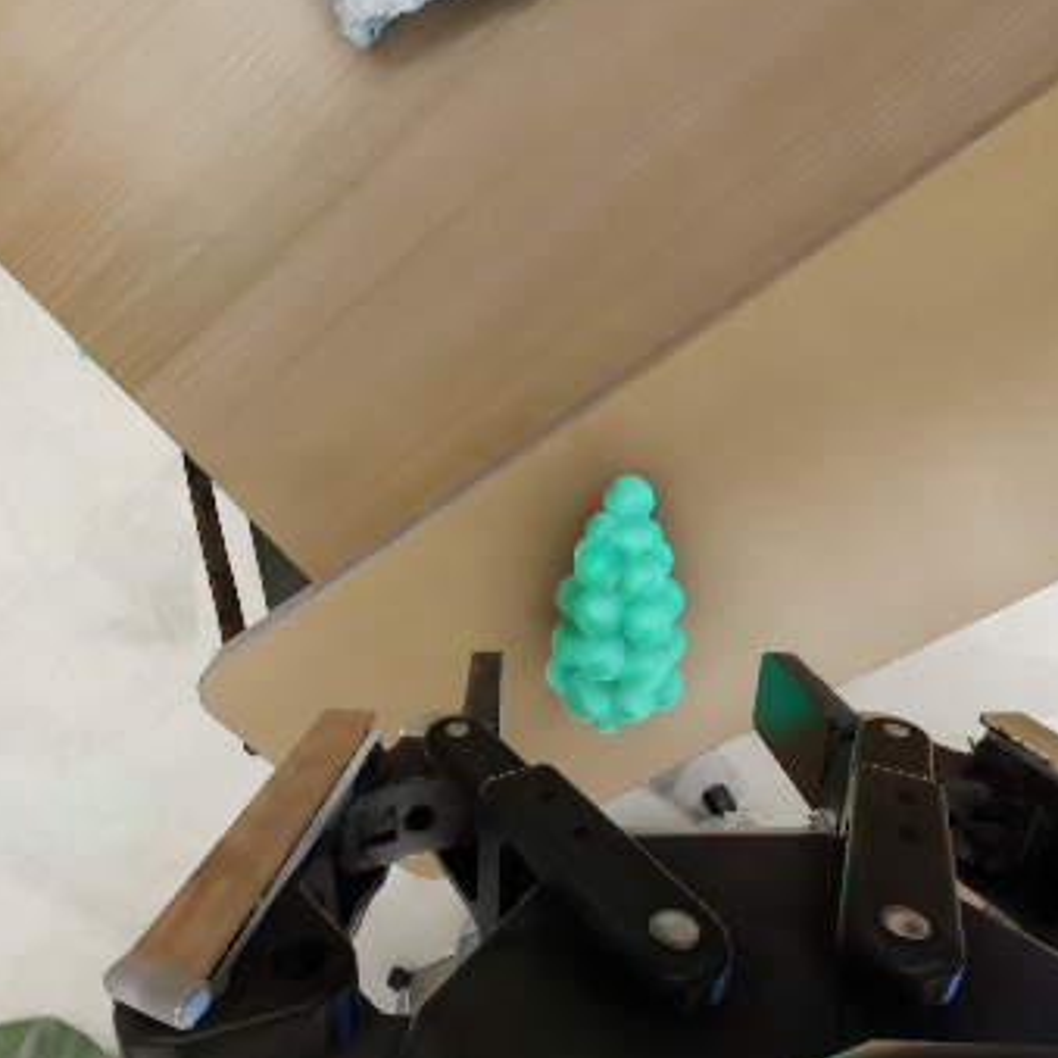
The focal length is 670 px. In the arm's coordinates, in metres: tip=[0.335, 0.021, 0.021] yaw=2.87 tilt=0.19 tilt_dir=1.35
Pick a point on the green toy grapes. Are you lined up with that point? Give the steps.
Green toy grapes: at (613, 681)
Where the gripper would land: (611, 621)
Error right in the picture ≈ 0.003 m
Error up in the picture ≈ -0.022 m
Picture right, in the arm's axes = (cos(yaw), sin(yaw)) = (cos(2.87), sin(2.87)) = (-0.963, 0.268)
Picture up, in the arm's axes = (-sin(yaw), cos(yaw)) = (-0.268, -0.963)
Move = error right · picture right + error up · picture up = 0.003 · (-0.963, 0.268) + (-0.022) · (-0.268, -0.963) = (0.003, 0.022) m
Target = tip + move = (0.335, 0.021) + (0.003, 0.022) = (0.338, 0.043) m
Length of the move = √(0.003² + 0.022²) = 0.022 m
Lined up (within 0.02 m)? 0.022 ≥ 0.02, so no
